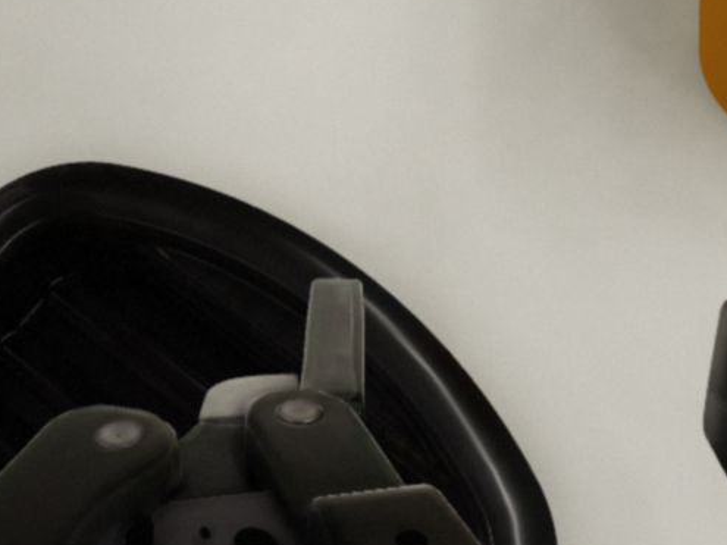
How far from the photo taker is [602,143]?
0.30 metres

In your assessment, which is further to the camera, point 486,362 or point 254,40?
point 254,40

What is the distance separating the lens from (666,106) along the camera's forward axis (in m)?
0.30

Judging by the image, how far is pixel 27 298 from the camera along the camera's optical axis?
11.02 inches

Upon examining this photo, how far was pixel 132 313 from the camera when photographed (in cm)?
28.4

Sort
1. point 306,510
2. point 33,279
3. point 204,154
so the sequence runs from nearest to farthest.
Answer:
point 306,510 → point 33,279 → point 204,154

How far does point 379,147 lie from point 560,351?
0.222ft

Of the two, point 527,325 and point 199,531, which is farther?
point 527,325

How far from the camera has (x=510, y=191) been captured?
0.29 m

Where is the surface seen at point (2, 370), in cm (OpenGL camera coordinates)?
(-8.6, -2.4, -27.9)

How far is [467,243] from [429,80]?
0.150 feet

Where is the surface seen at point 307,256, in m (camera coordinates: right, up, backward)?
(-0.012, 0.004, -0.258)

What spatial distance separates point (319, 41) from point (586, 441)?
12.2 centimetres

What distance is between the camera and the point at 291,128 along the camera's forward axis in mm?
301

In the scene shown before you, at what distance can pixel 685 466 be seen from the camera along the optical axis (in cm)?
27.4

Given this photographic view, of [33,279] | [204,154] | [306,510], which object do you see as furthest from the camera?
[204,154]

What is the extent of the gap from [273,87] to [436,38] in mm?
45

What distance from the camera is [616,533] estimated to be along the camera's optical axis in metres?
0.27

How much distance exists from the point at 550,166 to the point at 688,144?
3.5cm

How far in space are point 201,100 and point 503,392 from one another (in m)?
0.11

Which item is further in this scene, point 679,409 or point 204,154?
point 204,154

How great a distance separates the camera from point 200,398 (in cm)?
27.5

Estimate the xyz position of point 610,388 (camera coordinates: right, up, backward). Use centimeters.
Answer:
(5.7, -2.7, -27.9)
